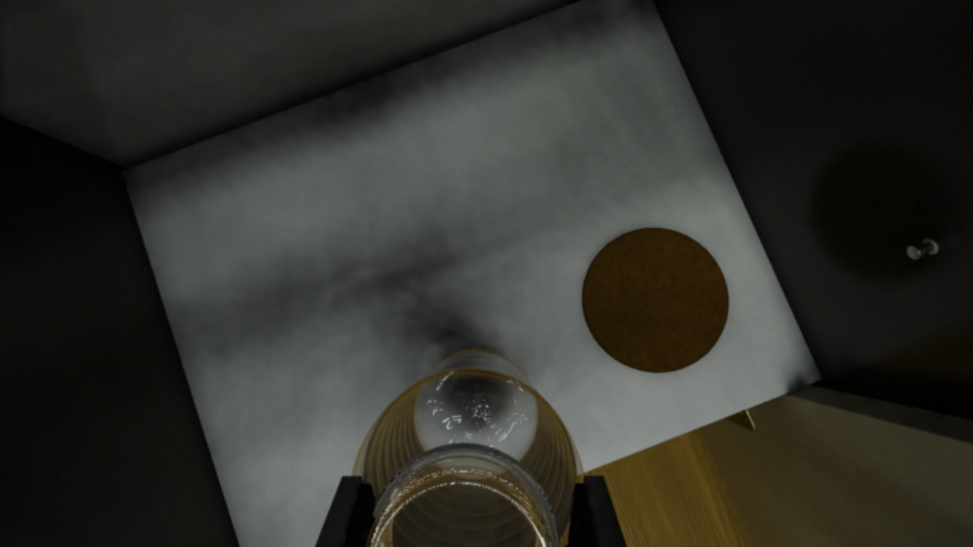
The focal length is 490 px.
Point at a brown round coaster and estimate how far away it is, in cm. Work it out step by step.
Location: (678, 320)
Endpoints: (581, 300), (728, 300)
Size in the image = 728 - 581 = 147 px
Actual size ≈ 9.1 cm
Distance = focal length × actual size / size in the image = 490 × 9.1 / 147 = 30.3 cm
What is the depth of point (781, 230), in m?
0.29
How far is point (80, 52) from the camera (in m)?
0.23
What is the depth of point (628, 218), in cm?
31.4
